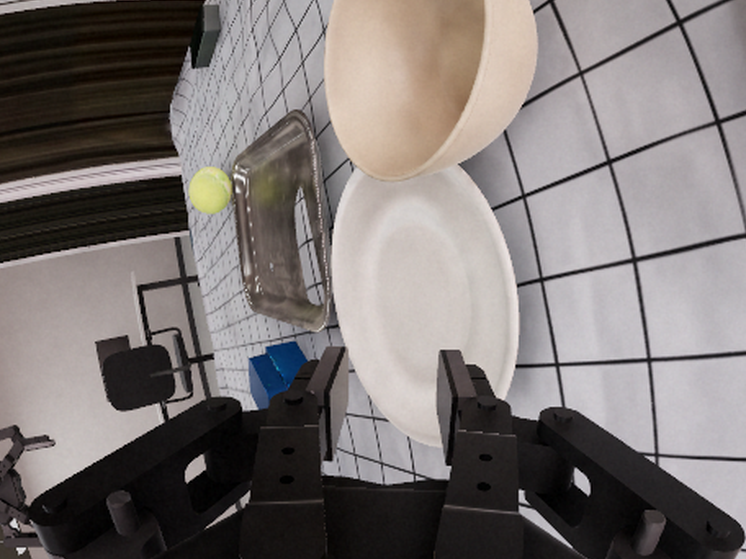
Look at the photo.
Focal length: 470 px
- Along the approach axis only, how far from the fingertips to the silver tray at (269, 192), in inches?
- It's 13.8 in.
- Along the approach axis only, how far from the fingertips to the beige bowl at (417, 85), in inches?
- It's 4.4 in.
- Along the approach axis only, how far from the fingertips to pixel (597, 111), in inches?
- It's 1.5 in.
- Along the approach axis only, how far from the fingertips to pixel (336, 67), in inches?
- It's 4.1 in.
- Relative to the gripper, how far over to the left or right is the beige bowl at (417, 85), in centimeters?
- About 1.1 cm to the right, I think.
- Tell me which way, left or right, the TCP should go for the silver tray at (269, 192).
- I'm going with left.
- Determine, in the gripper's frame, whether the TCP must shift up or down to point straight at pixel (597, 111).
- In the tool frame, pointing straight at pixel (597, 111) requires the gripper to move up.
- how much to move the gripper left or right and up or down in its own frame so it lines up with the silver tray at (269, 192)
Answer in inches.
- It's 5.4 in to the left and 2.0 in up in the gripper's frame.
